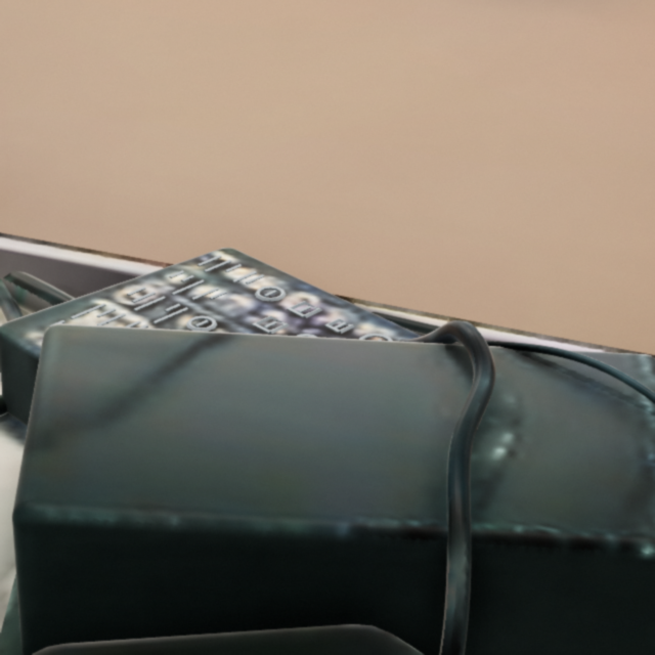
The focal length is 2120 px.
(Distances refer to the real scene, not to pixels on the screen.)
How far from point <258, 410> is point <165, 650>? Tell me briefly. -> Best guess: 7.5 centimeters.
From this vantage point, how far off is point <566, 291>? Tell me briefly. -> Roughly 61.5 centimeters.
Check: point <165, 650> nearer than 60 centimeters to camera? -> Yes
